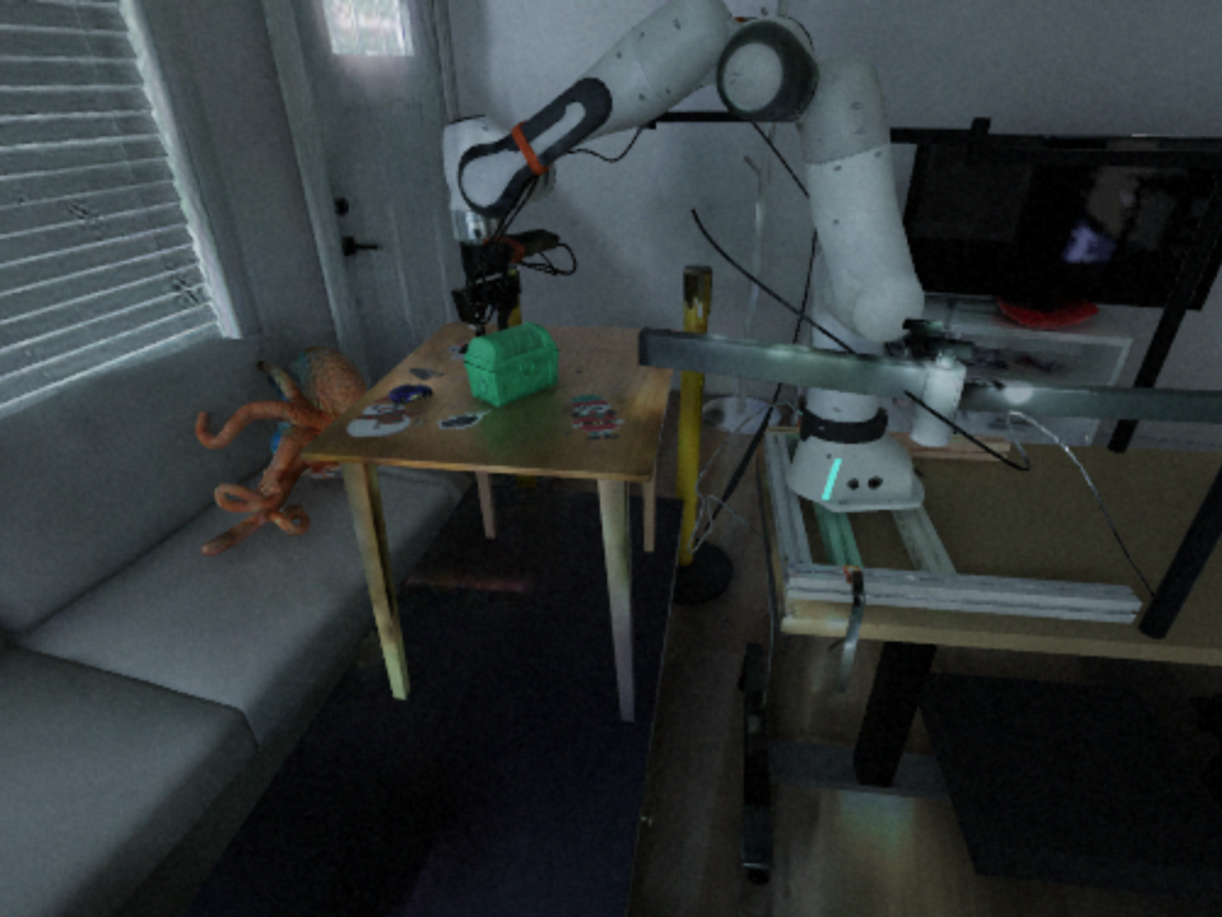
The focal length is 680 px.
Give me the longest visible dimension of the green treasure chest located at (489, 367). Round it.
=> roughly 15cm
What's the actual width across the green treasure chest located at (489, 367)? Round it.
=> roughly 11cm
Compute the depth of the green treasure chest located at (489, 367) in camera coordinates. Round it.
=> roughly 105cm
